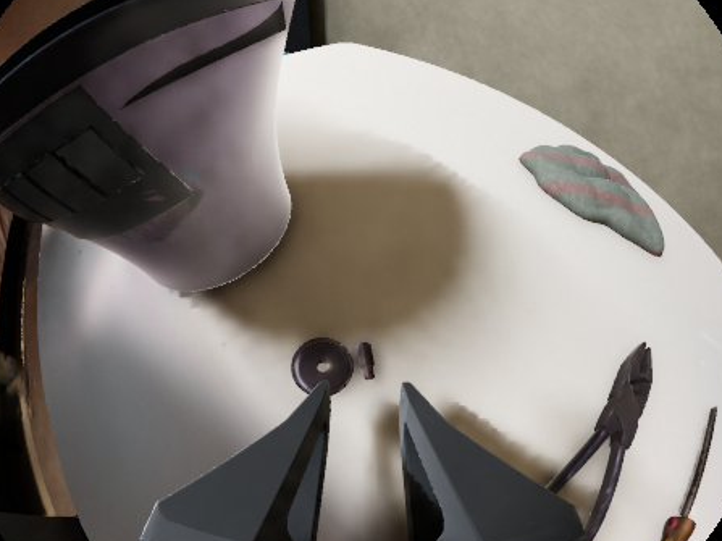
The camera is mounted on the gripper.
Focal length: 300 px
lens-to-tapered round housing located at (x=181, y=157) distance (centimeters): 7.8
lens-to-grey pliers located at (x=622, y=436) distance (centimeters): 10.2
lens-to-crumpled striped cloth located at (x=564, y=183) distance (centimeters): 20.9
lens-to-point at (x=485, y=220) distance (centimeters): 20.3
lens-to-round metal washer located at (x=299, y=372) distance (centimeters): 14.0
